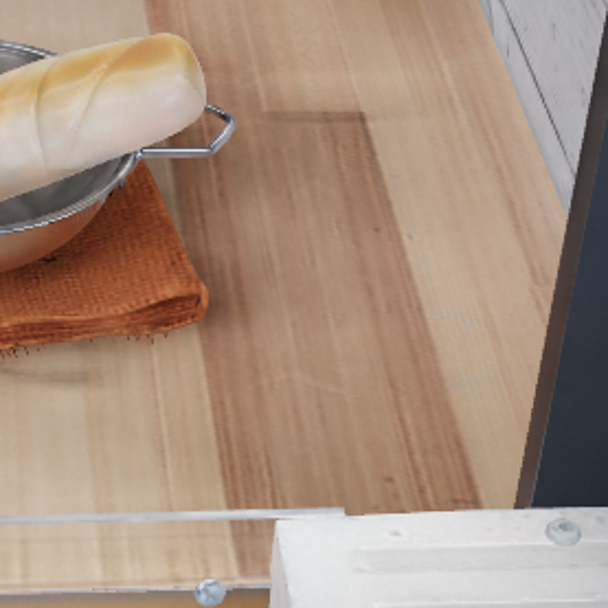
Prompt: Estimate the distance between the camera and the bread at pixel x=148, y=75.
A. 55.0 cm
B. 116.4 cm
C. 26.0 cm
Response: A.

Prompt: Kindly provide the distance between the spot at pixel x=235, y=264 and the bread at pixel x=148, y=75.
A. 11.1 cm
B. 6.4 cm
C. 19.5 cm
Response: B.

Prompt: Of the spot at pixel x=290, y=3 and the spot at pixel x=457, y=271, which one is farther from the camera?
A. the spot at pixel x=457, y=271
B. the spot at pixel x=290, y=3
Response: B.

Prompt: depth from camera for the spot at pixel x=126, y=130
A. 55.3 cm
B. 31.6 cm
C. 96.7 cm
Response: A.

